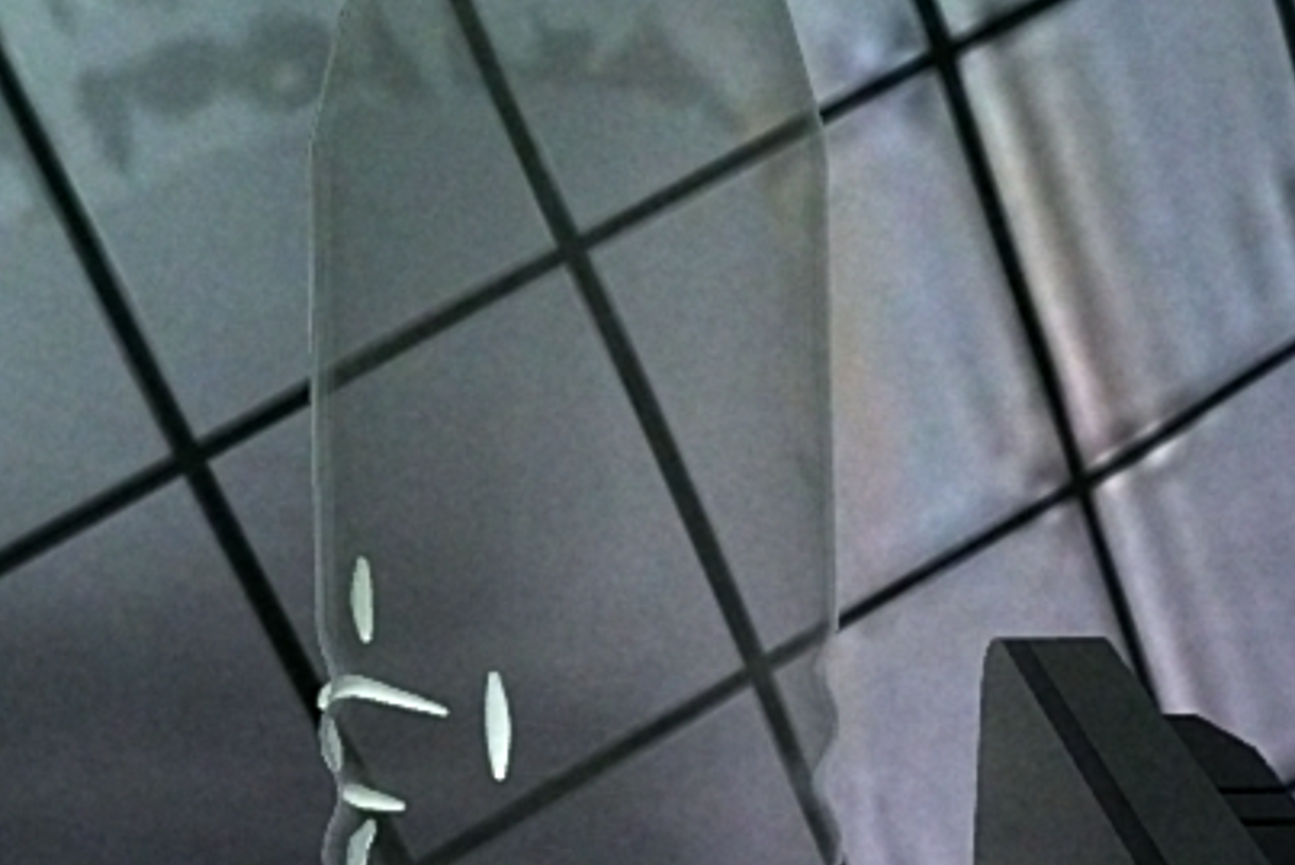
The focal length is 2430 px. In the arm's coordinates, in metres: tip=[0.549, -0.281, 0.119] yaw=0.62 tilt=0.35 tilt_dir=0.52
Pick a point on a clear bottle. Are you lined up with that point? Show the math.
Clear bottle: pixel (547, 332)
Where the gripper would land: (205, 472)
Gap right in the picture ~ 0.014 m
Gap up in the picture ~ 0.022 m
Picture right, in the arm's axes = (cos(yaw), sin(yaw)) = (cos(0.62), sin(0.62)) = (0.814, 0.581)
Picture up, in the arm's axes = (-sin(yaw), cos(yaw)) = (-0.581, 0.814)
Move = gap right * picture right + gap up * picture up = 0.014 * (0.814, 0.581) + 0.022 * (-0.581, 0.814) = (-0.001, 0.026) m
Goal = tip + move = (0.549, -0.281) + (-0.001, 0.026) = (0.548, -0.255) m
Length of the move = sqrt((-0.001)**2 + 0.026**2) = 0.026 m
Lined up (within 0.02 m)? 0.026 >= 0.02, so no
